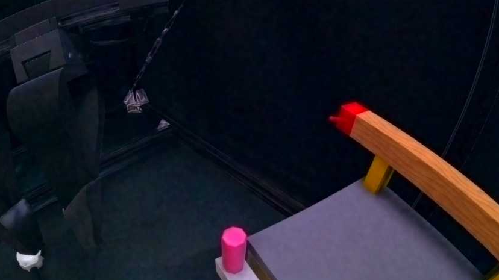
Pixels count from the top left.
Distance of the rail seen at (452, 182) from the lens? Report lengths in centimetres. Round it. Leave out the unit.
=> 12
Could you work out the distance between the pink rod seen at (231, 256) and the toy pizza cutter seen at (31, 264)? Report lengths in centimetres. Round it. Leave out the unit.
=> 29
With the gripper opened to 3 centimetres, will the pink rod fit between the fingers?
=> Yes
